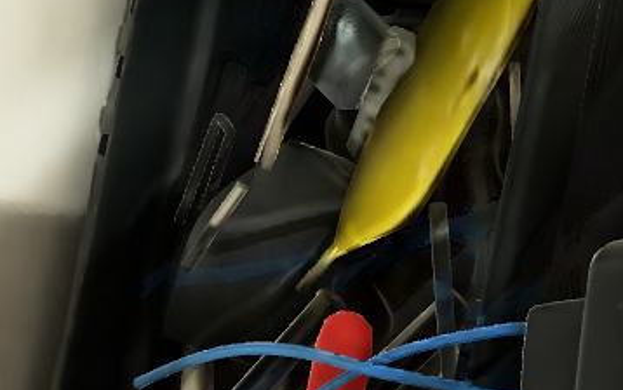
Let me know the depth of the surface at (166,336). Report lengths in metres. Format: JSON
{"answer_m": 1.25}
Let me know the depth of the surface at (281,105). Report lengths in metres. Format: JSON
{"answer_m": 1.20}
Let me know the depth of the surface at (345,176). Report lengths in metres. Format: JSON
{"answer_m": 1.22}
